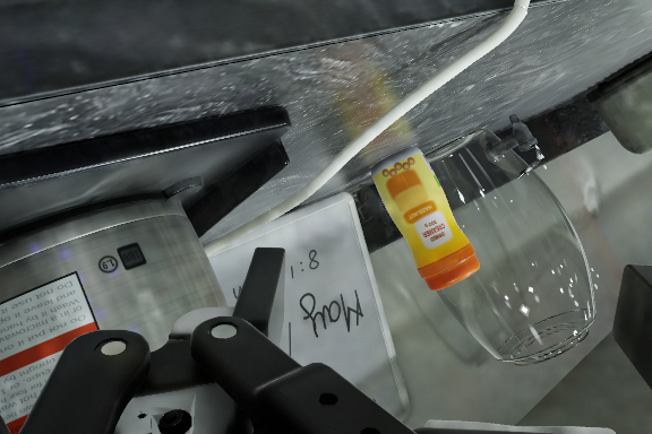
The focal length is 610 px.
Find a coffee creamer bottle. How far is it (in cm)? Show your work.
Position in the image: (423, 208)
Edges: (392, 155), (443, 256)
Apparent size = √((443 - 392)² + (256 - 155)²) = 113 px
Physical size ≈ 13.6 cm
Distance = focal length · physical size / apparent size = 610 · 13.6 / 113 = 73.4 cm
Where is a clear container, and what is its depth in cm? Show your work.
Position in the image: (535, 301)
Edges: (453, 140), (549, 359)
Apparent size = √((549 - 453)² + (359 - 140)²) = 239 px
Physical size ≈ 35.5 cm
Distance = focal length · physical size / apparent size = 610 · 35.5 / 239 = 90.6 cm
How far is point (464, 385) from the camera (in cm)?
99.5
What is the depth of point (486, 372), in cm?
103.0
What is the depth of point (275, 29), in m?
0.254
